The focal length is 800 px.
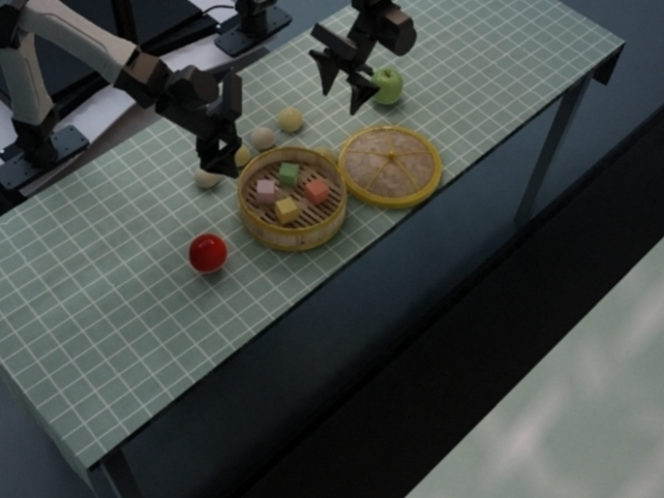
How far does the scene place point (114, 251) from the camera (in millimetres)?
1559

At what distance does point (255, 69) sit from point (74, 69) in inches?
16.23

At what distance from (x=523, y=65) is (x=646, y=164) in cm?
106.8

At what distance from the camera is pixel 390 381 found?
2.255 metres

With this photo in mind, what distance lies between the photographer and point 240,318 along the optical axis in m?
1.488

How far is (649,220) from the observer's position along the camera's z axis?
8.657 feet

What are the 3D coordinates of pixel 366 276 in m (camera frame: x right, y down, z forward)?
(0.106, 0.084, 2.454)

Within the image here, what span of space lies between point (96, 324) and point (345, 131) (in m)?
0.688

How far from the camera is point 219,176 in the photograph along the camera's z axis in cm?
168.1

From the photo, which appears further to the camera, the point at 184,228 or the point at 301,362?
the point at 301,362

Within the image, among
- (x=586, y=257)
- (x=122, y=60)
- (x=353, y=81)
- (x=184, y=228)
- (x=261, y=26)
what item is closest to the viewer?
(x=122, y=60)

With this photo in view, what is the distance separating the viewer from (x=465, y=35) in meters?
1.978

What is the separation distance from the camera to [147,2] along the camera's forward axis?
1.959 metres

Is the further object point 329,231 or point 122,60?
point 329,231

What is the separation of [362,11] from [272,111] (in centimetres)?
39.8

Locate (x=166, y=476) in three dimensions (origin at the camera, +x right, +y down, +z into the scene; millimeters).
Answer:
(-433, 594, 2064)

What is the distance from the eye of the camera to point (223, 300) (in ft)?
4.954

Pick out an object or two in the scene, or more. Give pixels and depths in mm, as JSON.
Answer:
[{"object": "red apple", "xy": [210, 256], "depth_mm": 1484}, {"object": "bamboo steamer basket", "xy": [333, 175], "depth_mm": 1660}, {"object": "woven bamboo steamer lid", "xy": [394, 160], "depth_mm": 1681}]
